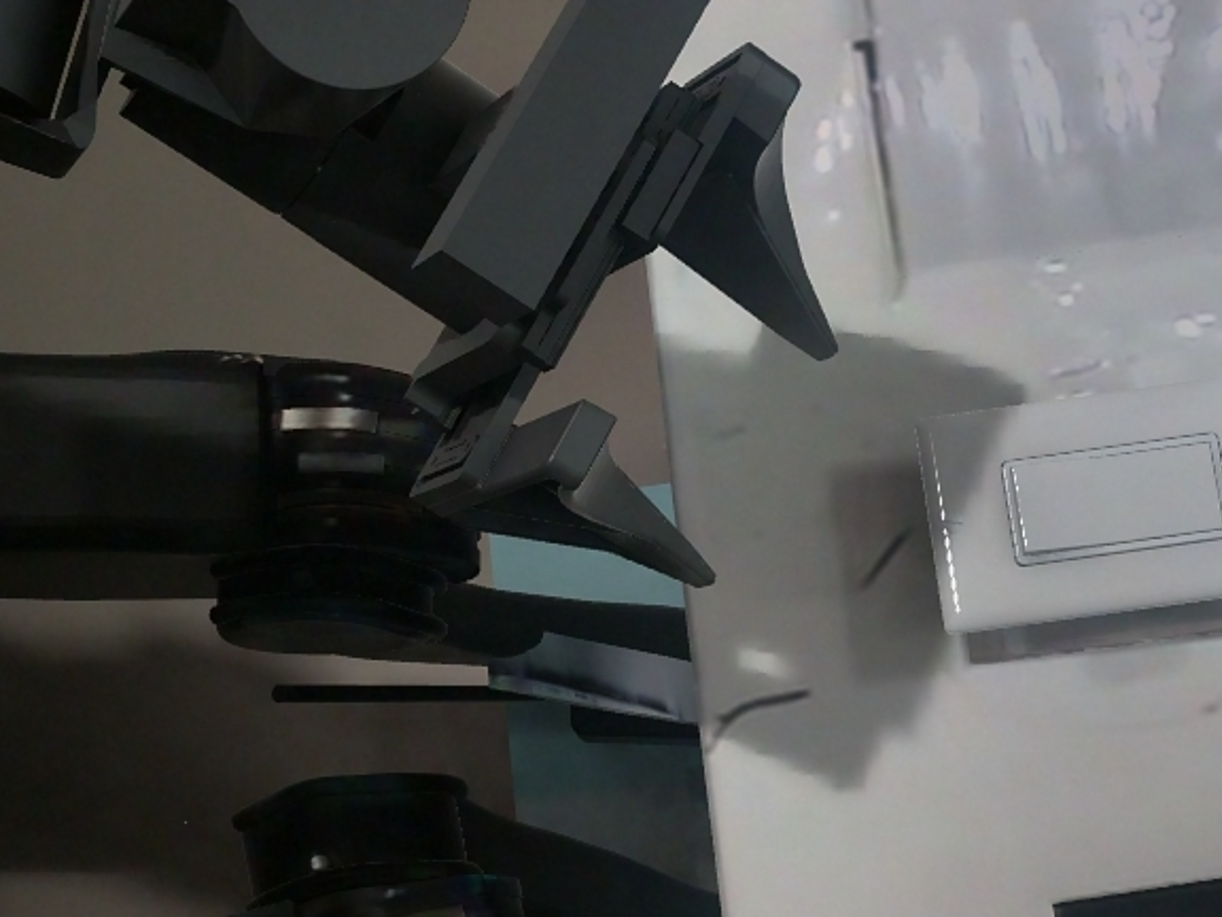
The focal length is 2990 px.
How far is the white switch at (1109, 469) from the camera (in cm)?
91.1
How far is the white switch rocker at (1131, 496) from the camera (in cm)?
88.4
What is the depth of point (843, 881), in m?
0.90
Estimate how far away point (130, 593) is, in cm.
125.6
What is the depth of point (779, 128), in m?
0.77
